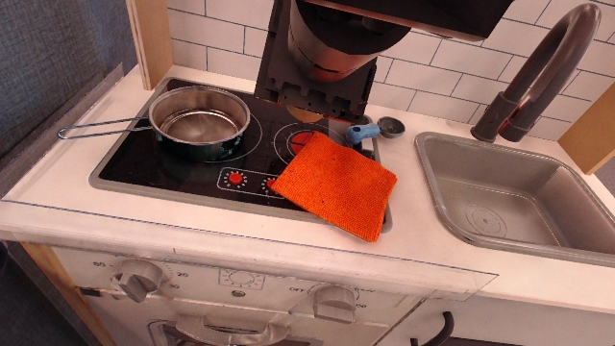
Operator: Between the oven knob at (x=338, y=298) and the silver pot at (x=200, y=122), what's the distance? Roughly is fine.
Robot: ~9 inches
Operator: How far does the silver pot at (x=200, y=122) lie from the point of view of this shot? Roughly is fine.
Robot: 14 inches, roughly.
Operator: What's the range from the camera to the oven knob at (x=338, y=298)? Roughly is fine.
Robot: Its depth is about 11 inches.
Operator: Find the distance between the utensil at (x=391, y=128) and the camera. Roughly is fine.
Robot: Its depth is about 16 inches.
